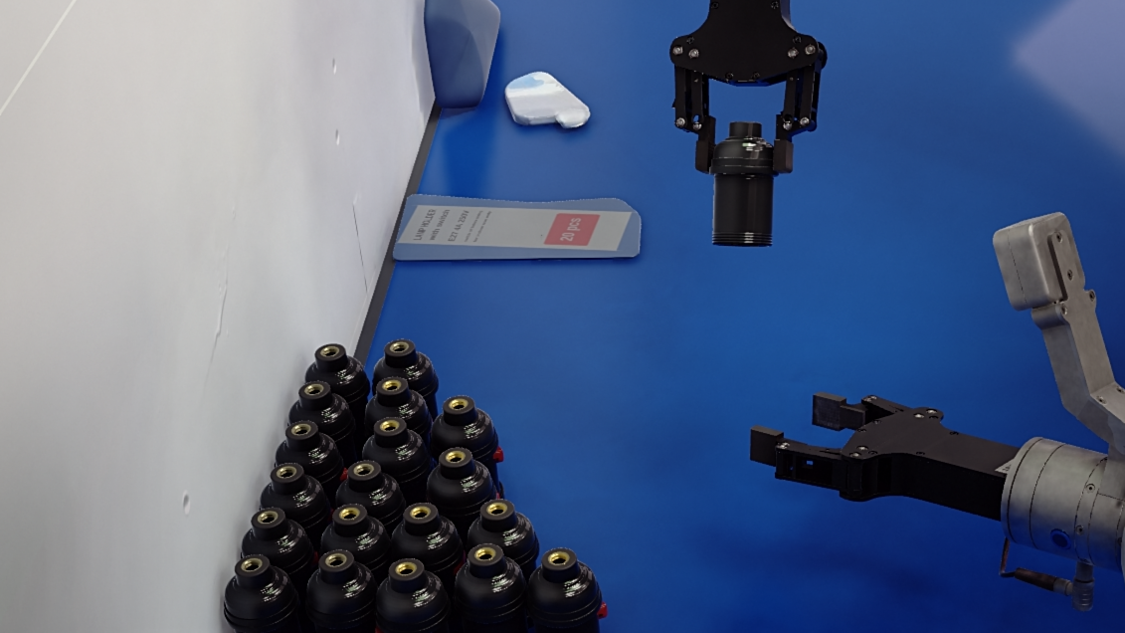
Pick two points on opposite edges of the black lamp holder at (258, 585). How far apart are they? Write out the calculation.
Real span ≈ 4.0 cm
Edge pixels: (224, 593), (298, 593)
Span in pixels = 298 - 224 = 74 px
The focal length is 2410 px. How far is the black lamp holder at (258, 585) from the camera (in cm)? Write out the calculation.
Distance from the camera = focal length * real span / span in pixels = 2410 * 4.0 / 74 = 130.3 cm
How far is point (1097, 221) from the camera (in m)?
1.686
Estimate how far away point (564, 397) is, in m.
1.551
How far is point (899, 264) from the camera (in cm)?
165.8
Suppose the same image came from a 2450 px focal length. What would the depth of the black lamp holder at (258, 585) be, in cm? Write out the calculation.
Distance from the camera = focal length * real span / span in pixels = 2450 * 4.0 / 74 = 132.4 cm
